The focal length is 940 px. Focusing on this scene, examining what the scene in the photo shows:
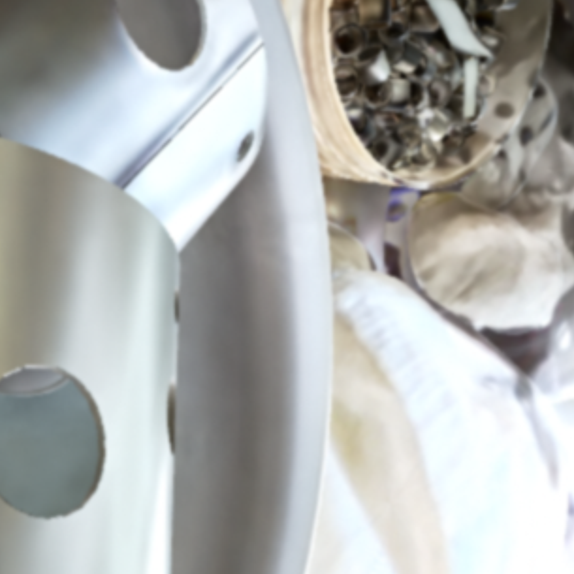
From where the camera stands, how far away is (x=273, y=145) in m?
0.238

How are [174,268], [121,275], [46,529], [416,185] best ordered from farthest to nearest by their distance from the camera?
[416,185] > [174,268] > [121,275] > [46,529]

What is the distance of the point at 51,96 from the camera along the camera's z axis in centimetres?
15.8

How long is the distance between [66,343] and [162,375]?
1.08 inches

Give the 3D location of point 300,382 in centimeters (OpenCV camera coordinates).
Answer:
(0.4, 2.7, 26.2)

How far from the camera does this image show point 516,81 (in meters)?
0.920

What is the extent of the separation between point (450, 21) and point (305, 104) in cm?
59.3

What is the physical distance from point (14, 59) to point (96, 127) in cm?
1.8

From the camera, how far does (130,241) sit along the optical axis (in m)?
0.164

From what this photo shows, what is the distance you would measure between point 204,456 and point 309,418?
3.7 centimetres

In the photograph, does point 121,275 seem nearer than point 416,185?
Yes

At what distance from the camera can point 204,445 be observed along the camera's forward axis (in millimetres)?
281

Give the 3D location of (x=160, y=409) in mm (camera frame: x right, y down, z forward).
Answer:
(-22, 22, 165)

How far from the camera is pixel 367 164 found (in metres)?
0.789

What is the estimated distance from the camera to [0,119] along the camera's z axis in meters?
0.150

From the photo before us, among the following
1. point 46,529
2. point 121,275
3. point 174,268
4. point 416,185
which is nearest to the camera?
point 46,529

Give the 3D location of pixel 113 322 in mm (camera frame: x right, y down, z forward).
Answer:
(-29, 6, 154)

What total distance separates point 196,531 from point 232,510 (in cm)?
1.8

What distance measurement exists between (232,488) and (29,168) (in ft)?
0.483

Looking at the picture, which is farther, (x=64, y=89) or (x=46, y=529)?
(x=64, y=89)

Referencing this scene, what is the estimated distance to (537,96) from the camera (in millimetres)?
932

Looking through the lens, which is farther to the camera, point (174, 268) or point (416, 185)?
point (416, 185)

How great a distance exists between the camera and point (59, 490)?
215mm
